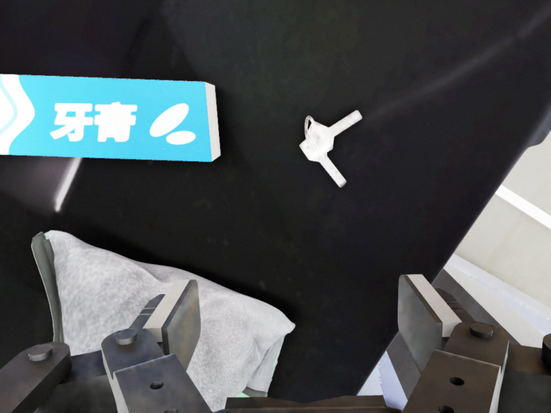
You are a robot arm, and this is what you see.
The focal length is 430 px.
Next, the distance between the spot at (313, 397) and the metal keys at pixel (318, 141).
21.9 cm
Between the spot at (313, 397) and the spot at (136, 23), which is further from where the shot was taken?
the spot at (313, 397)
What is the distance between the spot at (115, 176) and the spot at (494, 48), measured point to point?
29.3 cm
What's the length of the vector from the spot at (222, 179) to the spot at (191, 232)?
5.0 cm
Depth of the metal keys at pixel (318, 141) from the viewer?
31.8 cm
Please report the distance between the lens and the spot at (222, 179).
33.0 cm
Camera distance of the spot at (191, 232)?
34.0 cm
